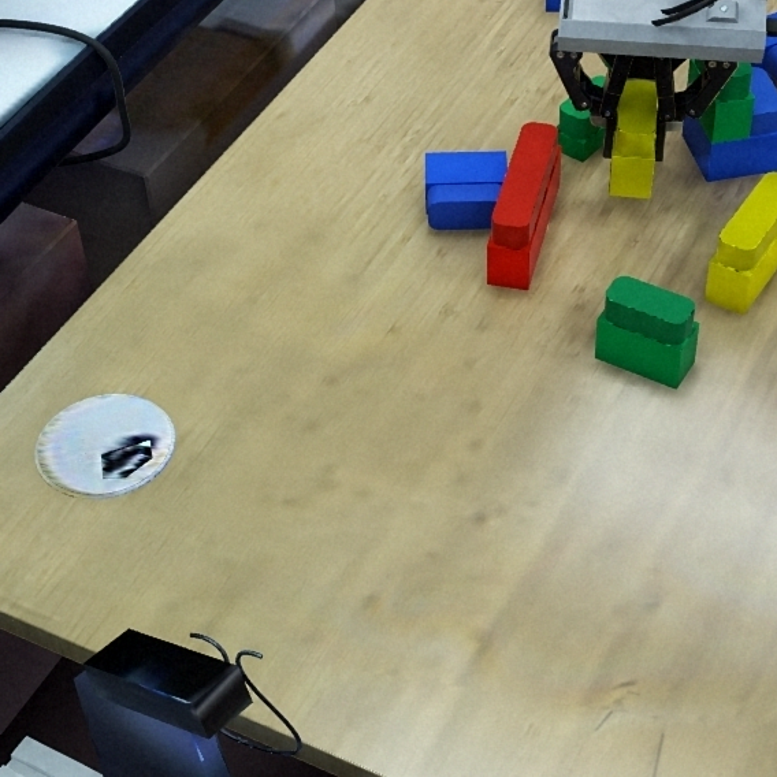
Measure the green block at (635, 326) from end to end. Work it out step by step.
Real size: about 7.0 cm
Opposite edges: (600, 314), (696, 348)
Apparent size = sqrt((696 - 600)^2 + (348 - 314)^2) = 102 px
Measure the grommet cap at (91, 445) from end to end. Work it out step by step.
Real size: about 9.0 cm
Opposite edges: (38, 445), (170, 445)
Apparent size = 170 - 38 = 132 px
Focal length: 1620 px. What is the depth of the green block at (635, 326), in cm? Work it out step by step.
Distance = focal length * real size / apparent size = 1620 * 7.0 / 102 = 111.2 cm
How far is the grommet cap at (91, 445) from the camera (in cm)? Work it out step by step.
Distance = focal length * real size / apparent size = 1620 * 9.0 / 132 = 110.5 cm
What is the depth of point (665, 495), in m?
1.048
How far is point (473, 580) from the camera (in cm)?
100.3
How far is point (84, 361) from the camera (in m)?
1.147
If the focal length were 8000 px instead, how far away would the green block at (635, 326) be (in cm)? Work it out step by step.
Distance = focal length * real size / apparent size = 8000 * 7.0 / 102 = 549.0 cm
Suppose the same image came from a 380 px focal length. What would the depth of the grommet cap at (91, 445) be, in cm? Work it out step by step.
Distance = focal length * real size / apparent size = 380 * 9.0 / 132 = 25.9 cm
